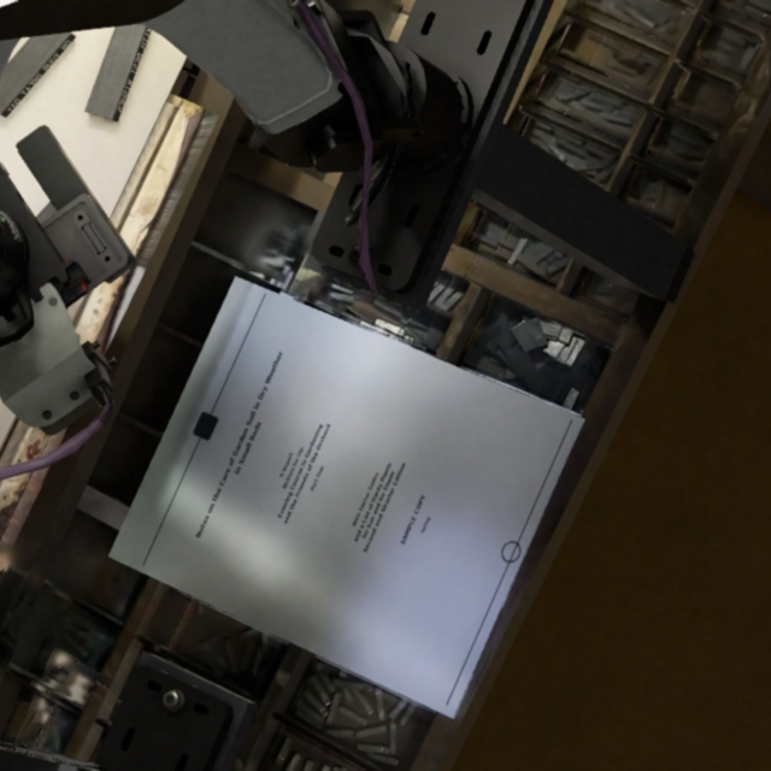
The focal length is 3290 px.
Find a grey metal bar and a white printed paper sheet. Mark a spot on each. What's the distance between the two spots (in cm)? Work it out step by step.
Grey metal bar: at (104, 96), depth ≈ 206.8 cm
White printed paper sheet: at (284, 452), depth ≈ 233.8 cm
Difference in the image plane ≈ 25.9 cm
Depth difference = 233.8 - 206.8 = 27.0 cm
Straight-line distance = √(difference in the image plane² + depth difference²) = √(25.9² + 27.0²) = 37.4 cm
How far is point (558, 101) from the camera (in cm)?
233.0
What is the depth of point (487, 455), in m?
2.287
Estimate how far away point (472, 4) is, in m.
1.932
